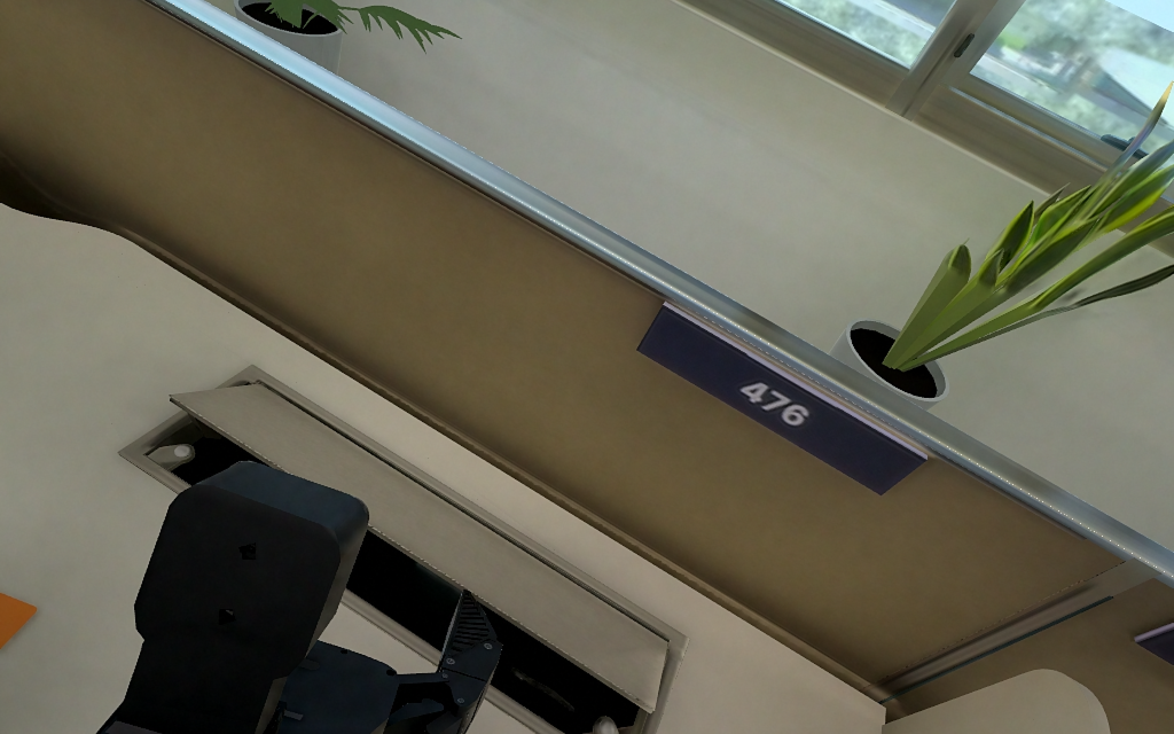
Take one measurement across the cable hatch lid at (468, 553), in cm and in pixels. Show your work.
True size ≈ 46.1 cm
Edges: (214, 388), (660, 678)
Size in the image = sqrt((660 - 214)^2 + (678 - 388)^2) = 532 px
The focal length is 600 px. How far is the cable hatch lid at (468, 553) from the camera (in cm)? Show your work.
Distance from the camera = focal length * true size / size in the image = 600 * 46.1 / 532 = 52.0 cm
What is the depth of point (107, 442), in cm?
50.9
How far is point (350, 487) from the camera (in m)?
0.507
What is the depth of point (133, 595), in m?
0.441
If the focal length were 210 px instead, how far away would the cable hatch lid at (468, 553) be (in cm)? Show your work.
Distance from the camera = focal length * true size / size in the image = 210 * 46.1 / 532 = 18.2 cm
